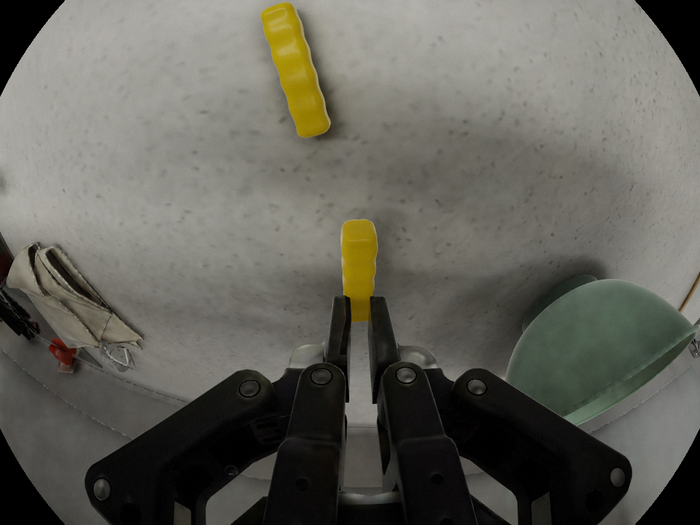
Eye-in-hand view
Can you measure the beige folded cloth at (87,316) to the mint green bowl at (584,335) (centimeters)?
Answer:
40.0 centimeters
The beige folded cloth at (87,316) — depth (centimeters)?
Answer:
17.7 centimeters
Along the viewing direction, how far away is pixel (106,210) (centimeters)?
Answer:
11.1 centimeters
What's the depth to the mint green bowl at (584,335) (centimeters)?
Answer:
9.5 centimeters
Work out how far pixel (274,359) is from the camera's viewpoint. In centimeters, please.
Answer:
21.1 centimeters
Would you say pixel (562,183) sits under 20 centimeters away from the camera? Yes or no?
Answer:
yes
